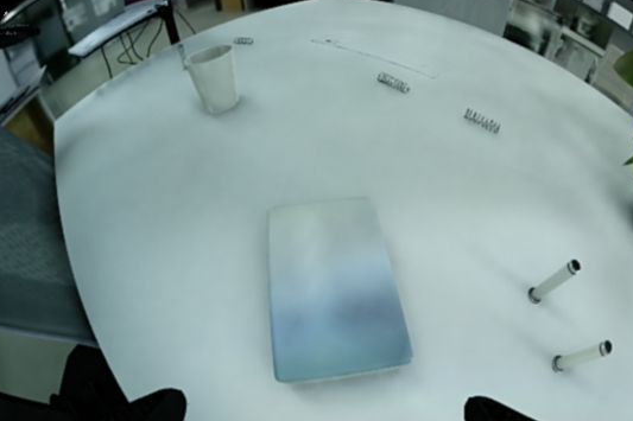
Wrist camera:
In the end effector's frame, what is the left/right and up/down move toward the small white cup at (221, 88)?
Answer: Centering the claw on the small white cup at (221, 88) means moving it 15.1 centimetres to the left and 13.8 centimetres up.
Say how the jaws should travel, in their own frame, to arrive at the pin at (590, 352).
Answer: The move that takes the tool tip to the pin at (590, 352), in its own frame, is 17.9 centimetres to the right, 4.6 centimetres down and 1.9 centimetres forward.
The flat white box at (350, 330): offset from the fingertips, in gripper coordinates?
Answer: The TCP reaches the flat white box at (350, 330) after a tool-frame translation of 1.2 centimetres to the right, 3.1 centimetres down and 5.5 centimetres forward.
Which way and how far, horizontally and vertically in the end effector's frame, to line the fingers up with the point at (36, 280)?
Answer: In the gripper's own frame, pointing the fingers straight at the point at (36, 280) calls for a shift of 29.2 centimetres to the left and 2.1 centimetres down.
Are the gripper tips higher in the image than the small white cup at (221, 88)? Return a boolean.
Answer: False.
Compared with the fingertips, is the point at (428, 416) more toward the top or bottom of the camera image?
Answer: The point at (428, 416) is closer to the bottom edge than the fingertips.
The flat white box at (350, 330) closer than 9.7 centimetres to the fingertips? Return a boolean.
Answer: True
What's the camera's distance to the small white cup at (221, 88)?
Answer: The z-distance from the camera to the small white cup at (221, 88) is 30.5 centimetres.
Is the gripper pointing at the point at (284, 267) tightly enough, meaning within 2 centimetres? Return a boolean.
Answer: False
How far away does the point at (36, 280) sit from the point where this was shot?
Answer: In this image, the depth of the point at (36, 280) is roughly 14.8 centimetres.
